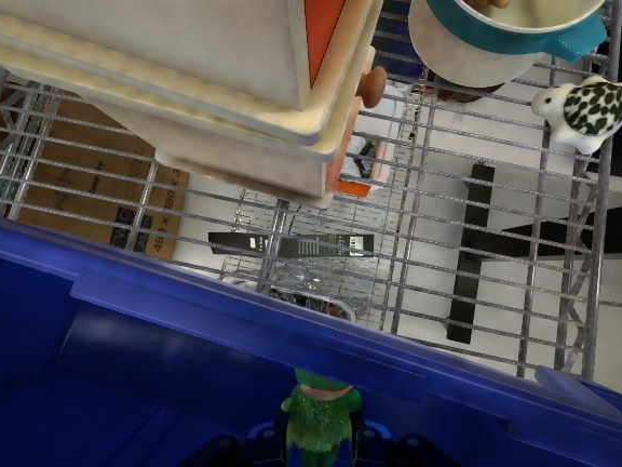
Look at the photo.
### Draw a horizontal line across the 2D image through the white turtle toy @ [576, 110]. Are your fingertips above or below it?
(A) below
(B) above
(A) below

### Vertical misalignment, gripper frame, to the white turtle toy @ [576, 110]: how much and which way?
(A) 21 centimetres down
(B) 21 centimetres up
(B) 21 centimetres up

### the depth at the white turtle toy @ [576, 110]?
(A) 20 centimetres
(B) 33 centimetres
(A) 20 centimetres

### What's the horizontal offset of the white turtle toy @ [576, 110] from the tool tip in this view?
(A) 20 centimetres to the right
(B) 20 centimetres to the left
(A) 20 centimetres to the right

